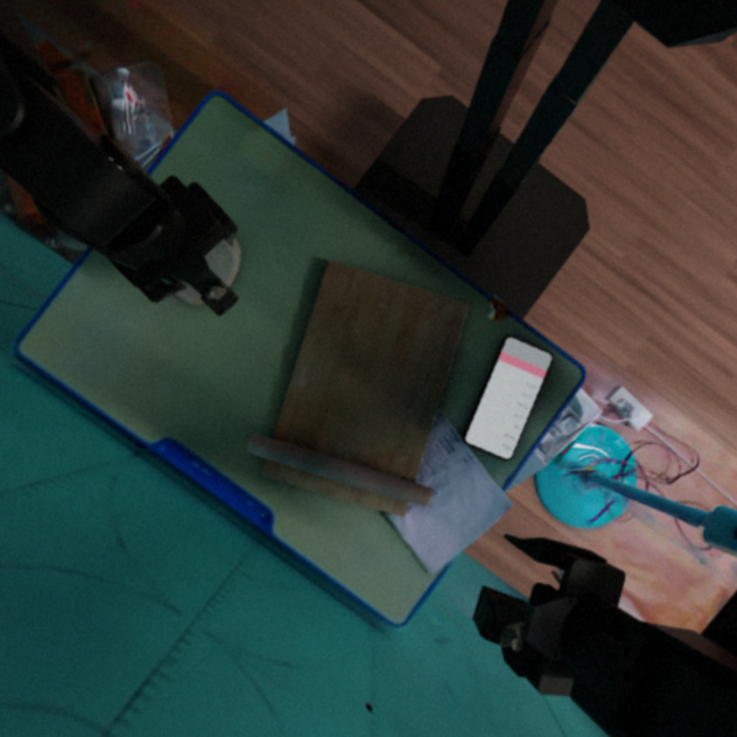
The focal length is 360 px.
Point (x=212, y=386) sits 507 millimeters from the camera.
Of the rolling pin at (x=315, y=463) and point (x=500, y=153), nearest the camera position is the rolling pin at (x=315, y=463).
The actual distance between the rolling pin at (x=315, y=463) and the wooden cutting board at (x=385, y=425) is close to 102 millimeters.
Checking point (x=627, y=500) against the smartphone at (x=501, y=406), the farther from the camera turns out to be point (x=627, y=500).
